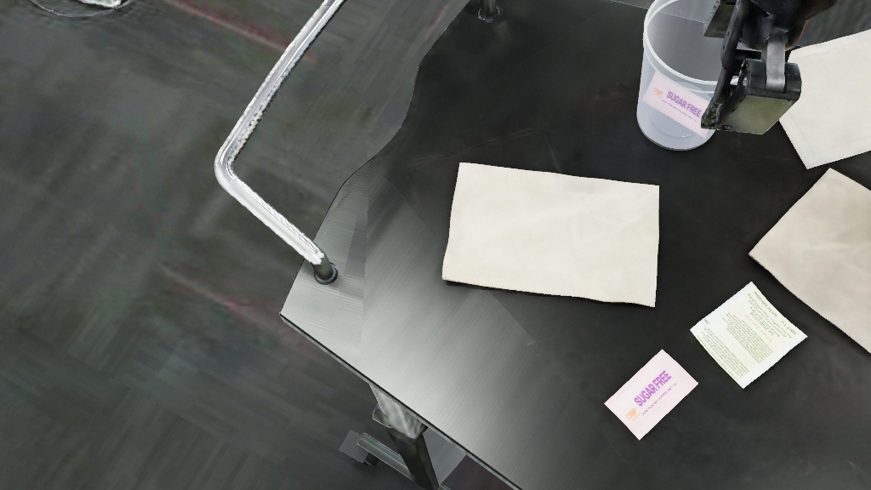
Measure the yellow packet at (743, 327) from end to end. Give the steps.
Real span: about 5.6 cm
Opposite edges: (723, 303), (773, 364)
Span in pixels = sqrt((773 - 723)^2 + (364 - 303)^2) = 79 px
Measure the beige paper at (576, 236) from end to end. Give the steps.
Real span: about 16.5 cm
Opposite edges: (450, 221), (658, 246)
Span in pixels = sqrt((658 - 450)^2 + (246 - 221)^2) = 209 px
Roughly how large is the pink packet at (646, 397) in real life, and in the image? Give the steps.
Real span: about 6.1 cm
Opposite edges: (622, 421), (680, 365)
Span in pixels = sqrt((680 - 622)^2 + (421 - 365)^2) = 81 px
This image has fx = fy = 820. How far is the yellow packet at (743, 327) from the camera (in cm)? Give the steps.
Distance = focal length * real span / span in pixels = 820 * 5.6 / 79 = 58.1 cm
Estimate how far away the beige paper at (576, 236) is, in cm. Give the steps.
Distance = focal length * real span / span in pixels = 820 * 16.5 / 209 = 64.7 cm
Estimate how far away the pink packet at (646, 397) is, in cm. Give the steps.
Distance = focal length * real span / span in pixels = 820 * 6.1 / 81 = 61.8 cm
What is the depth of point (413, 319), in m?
0.629
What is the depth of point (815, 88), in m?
0.691
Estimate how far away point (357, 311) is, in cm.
63.4
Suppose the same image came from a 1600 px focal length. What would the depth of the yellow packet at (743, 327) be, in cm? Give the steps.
Distance = focal length * real span / span in pixels = 1600 * 5.6 / 79 = 113.4 cm
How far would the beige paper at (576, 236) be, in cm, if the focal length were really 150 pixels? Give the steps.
Distance = focal length * real span / span in pixels = 150 * 16.5 / 209 = 11.8 cm
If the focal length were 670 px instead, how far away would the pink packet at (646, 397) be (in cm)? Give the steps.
Distance = focal length * real span / span in pixels = 670 * 6.1 / 81 = 50.5 cm
